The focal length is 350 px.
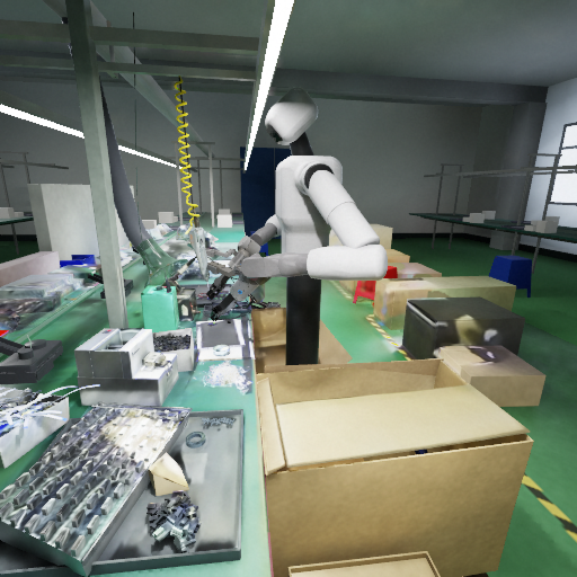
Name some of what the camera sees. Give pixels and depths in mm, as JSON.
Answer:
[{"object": "dark grey tray", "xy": [207, 465], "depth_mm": 638}, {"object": "green box", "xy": [166, 299], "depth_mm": 1204}]

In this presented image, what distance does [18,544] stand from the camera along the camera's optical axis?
18.82 inches

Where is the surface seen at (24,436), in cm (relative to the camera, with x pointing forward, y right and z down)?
(66.5, -50.3, 28.2)

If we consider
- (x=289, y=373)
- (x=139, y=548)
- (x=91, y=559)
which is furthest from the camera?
(x=289, y=373)

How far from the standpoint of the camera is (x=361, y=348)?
9.197ft

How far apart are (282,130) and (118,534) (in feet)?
3.431

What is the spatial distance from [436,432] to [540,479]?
1.273m

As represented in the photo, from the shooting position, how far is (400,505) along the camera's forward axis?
2.410 ft

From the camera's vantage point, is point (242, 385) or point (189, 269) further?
point (189, 269)

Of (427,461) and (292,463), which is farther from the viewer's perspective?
(427,461)

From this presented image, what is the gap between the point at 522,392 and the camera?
2051 millimetres

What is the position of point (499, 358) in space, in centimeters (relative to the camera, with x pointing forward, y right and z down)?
(221.6, 134.0, 44.7)

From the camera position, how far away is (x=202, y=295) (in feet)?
5.370

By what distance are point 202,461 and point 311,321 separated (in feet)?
2.330

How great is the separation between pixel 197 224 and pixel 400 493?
898 millimetres

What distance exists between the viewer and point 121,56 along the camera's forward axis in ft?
5.104

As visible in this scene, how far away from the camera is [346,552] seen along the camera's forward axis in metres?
0.759

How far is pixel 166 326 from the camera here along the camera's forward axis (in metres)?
1.229
